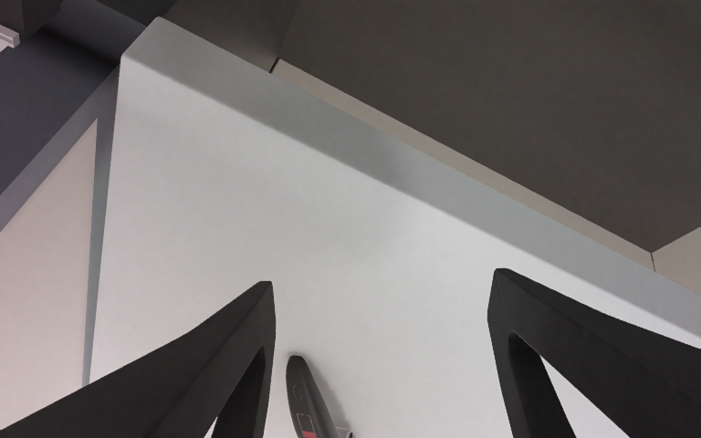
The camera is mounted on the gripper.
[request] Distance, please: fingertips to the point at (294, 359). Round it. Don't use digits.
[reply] eighteen centimetres
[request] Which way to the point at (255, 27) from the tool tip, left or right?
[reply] left
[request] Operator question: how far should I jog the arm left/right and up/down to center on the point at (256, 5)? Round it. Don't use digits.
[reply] left by nine centimetres, then up by three centimetres
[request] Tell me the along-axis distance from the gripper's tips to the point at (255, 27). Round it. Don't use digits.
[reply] forty-one centimetres
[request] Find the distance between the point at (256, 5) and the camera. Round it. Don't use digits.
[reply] forty-one centimetres
